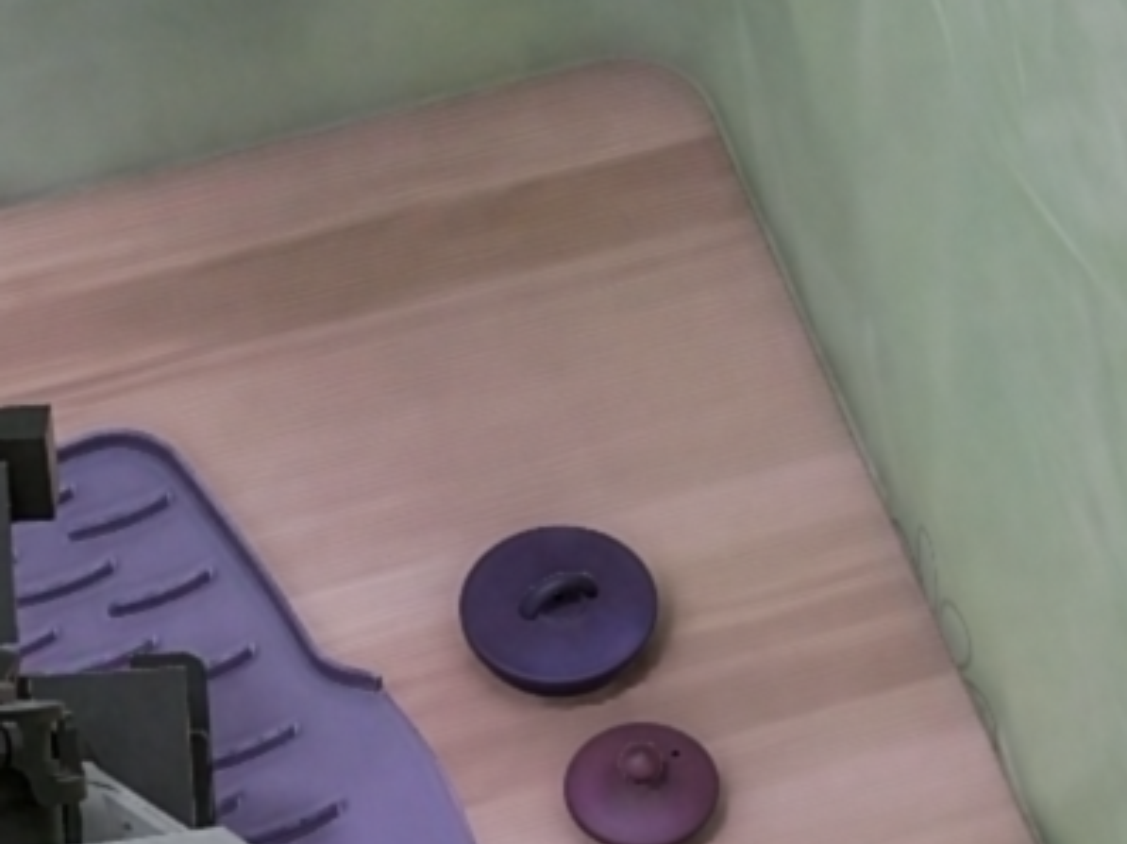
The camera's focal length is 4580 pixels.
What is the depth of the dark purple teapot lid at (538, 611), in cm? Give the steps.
Real span ≈ 5.9 cm
Edge pixels: (458, 611), (656, 611)
Apparent span = 656 - 458 = 198 px
Depth = focal length * real span / apparent span = 4580 * 5.9 / 198 = 136.5 cm
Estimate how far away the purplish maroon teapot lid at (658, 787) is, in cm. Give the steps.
Real span ≈ 4.5 cm
Edge pixels: (564, 787), (718, 787)
Apparent span = 718 - 564 = 154 px
Depth = focal length * real span / apparent span = 4580 * 4.5 / 154 = 133.8 cm
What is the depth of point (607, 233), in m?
1.47
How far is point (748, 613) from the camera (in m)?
1.39
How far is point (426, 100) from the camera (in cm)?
150.6
